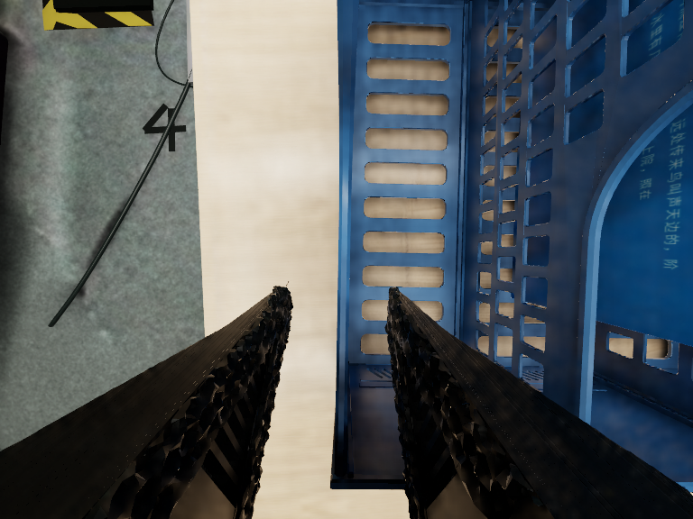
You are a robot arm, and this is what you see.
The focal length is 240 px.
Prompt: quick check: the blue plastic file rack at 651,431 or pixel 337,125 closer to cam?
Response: The blue plastic file rack at 651,431 is closer.

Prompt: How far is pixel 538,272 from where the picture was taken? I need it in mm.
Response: Roughly 101 mm.

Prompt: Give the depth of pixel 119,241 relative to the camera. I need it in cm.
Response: Roughly 74.2 cm.

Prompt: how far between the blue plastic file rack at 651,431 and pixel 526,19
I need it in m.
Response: It comes to 0.194 m.

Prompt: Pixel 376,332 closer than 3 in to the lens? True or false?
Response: false

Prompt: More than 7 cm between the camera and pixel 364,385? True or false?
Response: true

